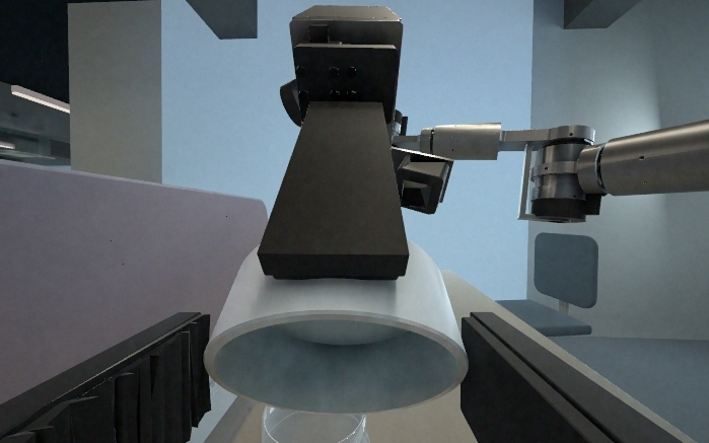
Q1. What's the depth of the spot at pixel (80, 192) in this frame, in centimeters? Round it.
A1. The spot at pixel (80, 192) lies at roughly 16 cm from the camera.

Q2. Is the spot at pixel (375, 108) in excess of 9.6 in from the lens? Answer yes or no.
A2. no

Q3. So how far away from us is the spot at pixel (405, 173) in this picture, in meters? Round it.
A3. From the lens, the spot at pixel (405, 173) is about 0.14 m away.

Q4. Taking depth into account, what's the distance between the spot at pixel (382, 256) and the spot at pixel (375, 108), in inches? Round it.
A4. The vector from the spot at pixel (382, 256) to the spot at pixel (375, 108) has a length of 3 in.

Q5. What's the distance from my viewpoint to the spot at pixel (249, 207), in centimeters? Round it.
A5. The distance between the lens and the spot at pixel (249, 207) is 38 cm.

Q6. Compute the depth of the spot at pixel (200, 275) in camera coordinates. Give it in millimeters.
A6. The distance between the lens and the spot at pixel (200, 275) is 271 mm.

